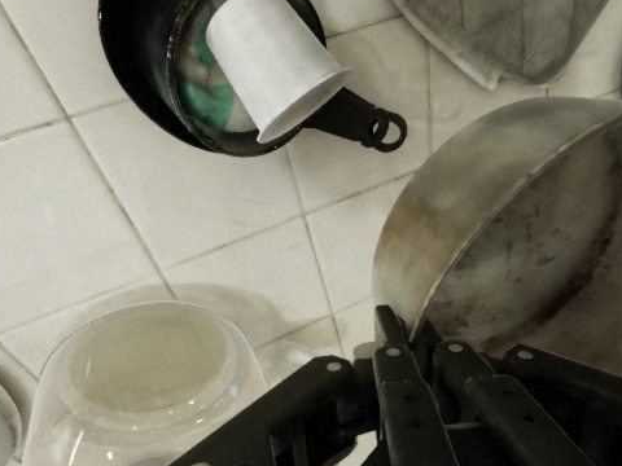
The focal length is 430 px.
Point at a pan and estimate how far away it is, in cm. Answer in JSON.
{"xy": [612, 236], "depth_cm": 22.8}
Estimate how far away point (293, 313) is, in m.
0.375
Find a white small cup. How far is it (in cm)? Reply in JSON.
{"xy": [261, 70], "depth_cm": 16.3}
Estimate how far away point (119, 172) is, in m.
0.255
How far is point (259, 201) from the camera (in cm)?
30.2
